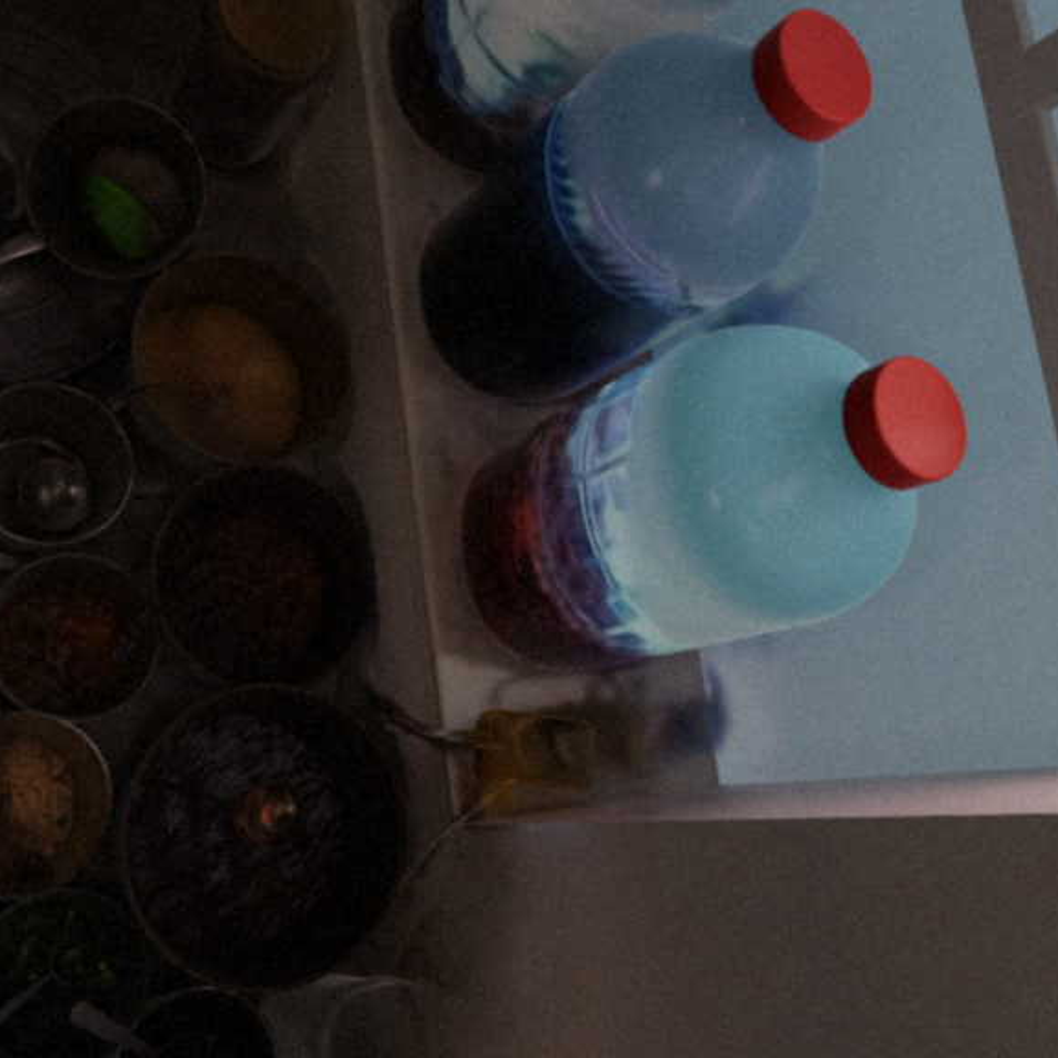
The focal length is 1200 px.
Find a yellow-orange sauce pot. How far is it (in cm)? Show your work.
Position in the image: (281, 399)
Endpoints: (125, 376), (343, 341)
Size in pixels = √((343 − 125)² + (376 − 341)²) = 221 px
True size ≈ 19.5 cm
Distance from the camera = focal length × true size / size in pixels = 1200 × 19.5 / 221 = 105.9 cm
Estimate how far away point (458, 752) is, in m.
0.948
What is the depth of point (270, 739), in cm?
104.9
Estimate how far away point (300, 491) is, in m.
1.059
